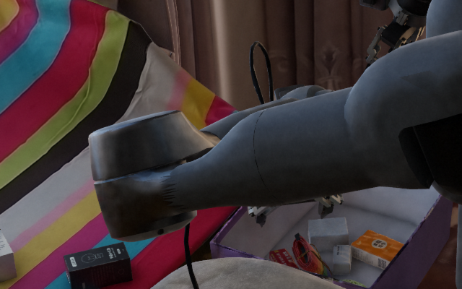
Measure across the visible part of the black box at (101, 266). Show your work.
Physical size ~ 8.7 cm
Edge pixels: (66, 275), (130, 260)
Size in the image = sqrt((130 - 66)**2 + (275 - 260)**2) = 66 px
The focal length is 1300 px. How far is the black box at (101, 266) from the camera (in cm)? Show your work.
Depth = focal length * physical size / size in the image = 1300 * 8.7 / 66 = 171.4 cm
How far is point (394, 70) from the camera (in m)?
1.040
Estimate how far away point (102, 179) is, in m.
1.224
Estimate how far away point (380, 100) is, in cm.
103.6
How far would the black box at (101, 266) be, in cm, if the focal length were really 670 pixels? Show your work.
Depth = focal length * physical size / size in the image = 670 * 8.7 / 66 = 88.3 cm
